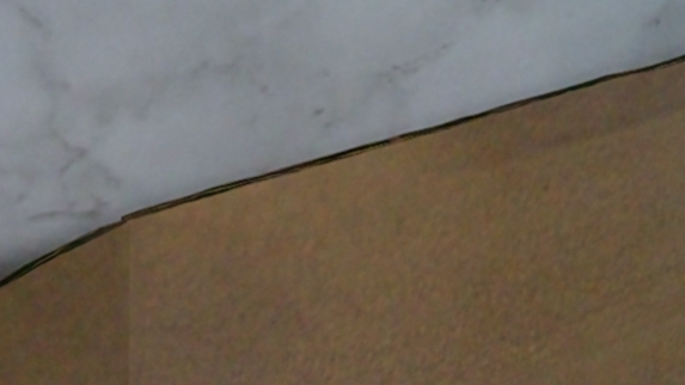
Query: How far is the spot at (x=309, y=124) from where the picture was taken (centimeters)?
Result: 24.1 centimeters
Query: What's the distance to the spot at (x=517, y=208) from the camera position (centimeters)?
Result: 19.9 centimeters
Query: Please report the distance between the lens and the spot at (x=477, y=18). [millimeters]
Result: 261 millimeters
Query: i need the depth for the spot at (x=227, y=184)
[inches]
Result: 6.4 inches
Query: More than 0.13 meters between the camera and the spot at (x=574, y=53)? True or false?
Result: true
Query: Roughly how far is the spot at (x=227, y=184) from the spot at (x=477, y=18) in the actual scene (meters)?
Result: 0.111 meters
